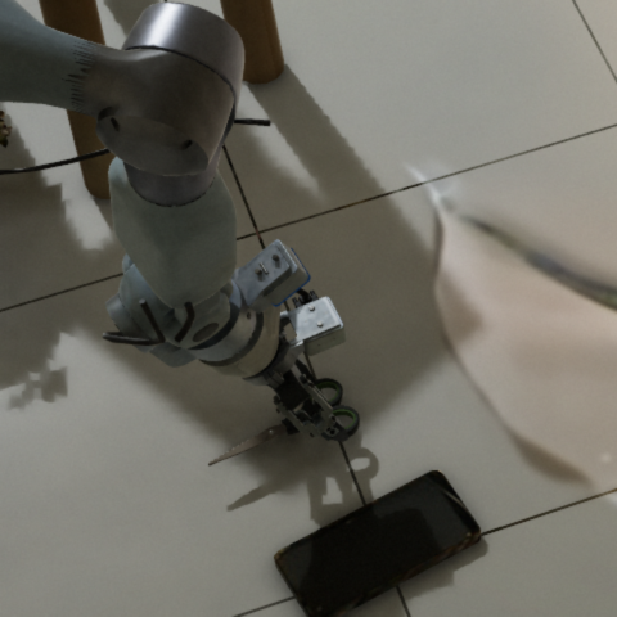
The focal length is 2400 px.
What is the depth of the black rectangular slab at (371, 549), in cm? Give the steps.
Real size: about 18.6 cm
Endpoints: (292, 592), (462, 501)
Apparent size = sqrt((462 - 292)^2 + (592 - 501)^2) = 193 px
Distance from the camera = focal length * real size / apparent size = 2400 * 18.6 / 193 = 231.3 cm
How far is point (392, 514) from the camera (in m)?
2.294
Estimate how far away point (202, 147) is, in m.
1.737
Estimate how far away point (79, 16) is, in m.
2.354
